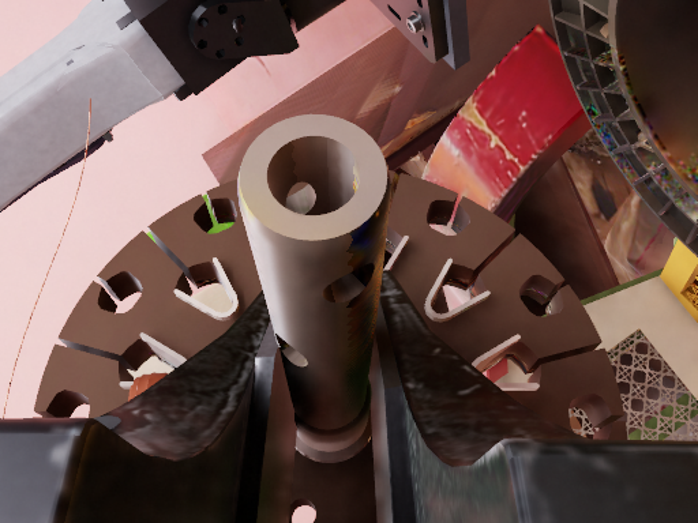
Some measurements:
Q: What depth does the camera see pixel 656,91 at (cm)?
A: About 22.4 cm.
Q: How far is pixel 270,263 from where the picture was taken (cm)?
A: 7.0 cm.
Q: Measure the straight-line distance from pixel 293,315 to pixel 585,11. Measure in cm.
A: Straight line: 17.9 cm.
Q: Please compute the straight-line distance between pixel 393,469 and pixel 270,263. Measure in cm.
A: Straight line: 3.3 cm.
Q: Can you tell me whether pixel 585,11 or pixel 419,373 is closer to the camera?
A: Looks like pixel 419,373.
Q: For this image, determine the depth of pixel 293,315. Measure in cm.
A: Maybe 8.0 cm.
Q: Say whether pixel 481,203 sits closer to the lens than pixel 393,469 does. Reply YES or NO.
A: NO
